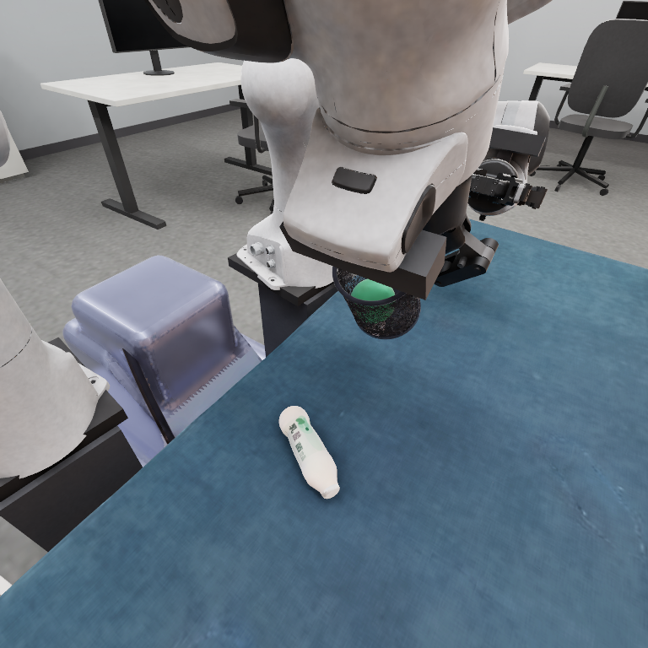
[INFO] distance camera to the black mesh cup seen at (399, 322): 40.7cm
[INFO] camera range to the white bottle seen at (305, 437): 44.3cm
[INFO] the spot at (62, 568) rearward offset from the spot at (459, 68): 22.4cm
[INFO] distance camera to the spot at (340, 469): 45.3cm
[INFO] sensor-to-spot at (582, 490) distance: 44.2cm
